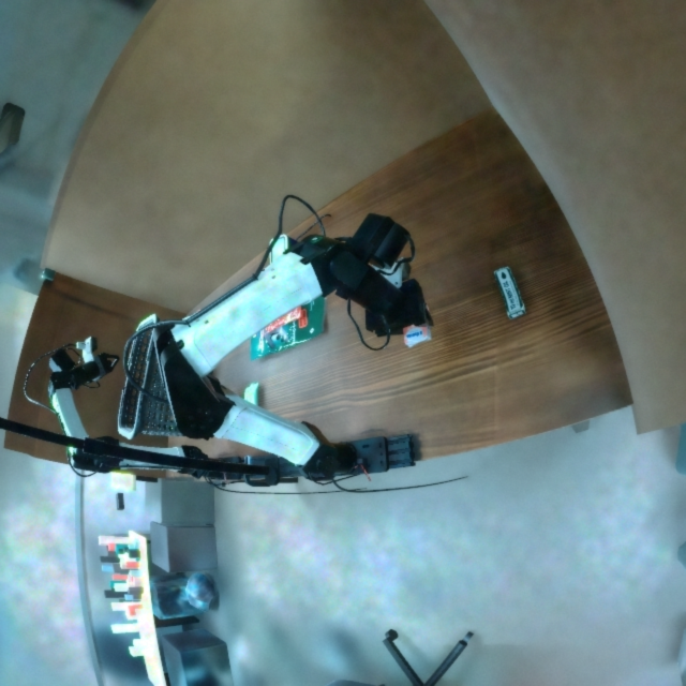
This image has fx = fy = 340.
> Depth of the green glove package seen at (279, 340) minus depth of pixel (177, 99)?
~13.3 inches
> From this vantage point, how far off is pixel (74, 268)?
~43.7 inches
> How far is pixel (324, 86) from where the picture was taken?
~25.5 inches
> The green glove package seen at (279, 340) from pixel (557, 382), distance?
~28.3 inches
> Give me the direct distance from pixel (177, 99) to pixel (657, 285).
~37.7 inches
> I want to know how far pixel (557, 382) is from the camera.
~18.3 inches
